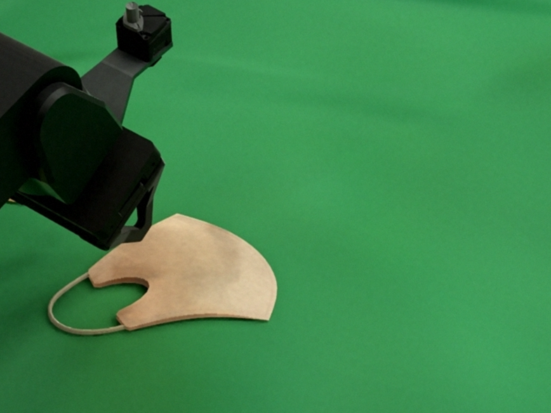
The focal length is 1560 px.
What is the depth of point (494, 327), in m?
1.03
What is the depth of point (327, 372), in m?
0.99
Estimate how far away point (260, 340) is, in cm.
100.3
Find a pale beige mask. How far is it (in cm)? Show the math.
Pixel: (213, 285)
Opposite edges: (74, 279), (268, 263)
Apparent size = sqrt((268 - 74)^2 + (279 - 263)^2) = 195 px
True size ≈ 13.1 cm
Distance from the camera = focal length * true size / apparent size = 1560 * 13.1 / 195 = 104.8 cm
